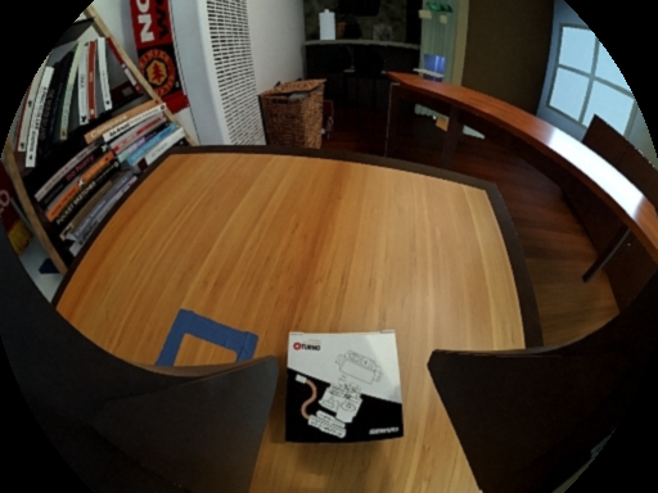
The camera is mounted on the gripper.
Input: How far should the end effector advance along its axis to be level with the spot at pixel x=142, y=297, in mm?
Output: ~66 mm
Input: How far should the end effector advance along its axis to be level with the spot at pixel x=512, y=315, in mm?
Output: ~53 mm
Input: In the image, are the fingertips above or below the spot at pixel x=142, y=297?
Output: below
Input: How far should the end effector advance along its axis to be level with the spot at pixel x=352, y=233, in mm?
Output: ~132 mm
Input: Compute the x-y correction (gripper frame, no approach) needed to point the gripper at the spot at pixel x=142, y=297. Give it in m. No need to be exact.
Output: 0.19 m to the left, then 0.02 m down
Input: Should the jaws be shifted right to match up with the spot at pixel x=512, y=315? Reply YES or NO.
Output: YES
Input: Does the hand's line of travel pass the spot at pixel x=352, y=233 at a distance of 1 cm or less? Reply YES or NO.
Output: NO
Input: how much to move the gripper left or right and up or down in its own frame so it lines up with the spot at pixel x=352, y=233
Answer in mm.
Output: 9 mm to the right, then 20 mm up
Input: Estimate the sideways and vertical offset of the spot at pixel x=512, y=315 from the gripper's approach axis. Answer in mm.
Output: 151 mm to the right, then 29 mm down
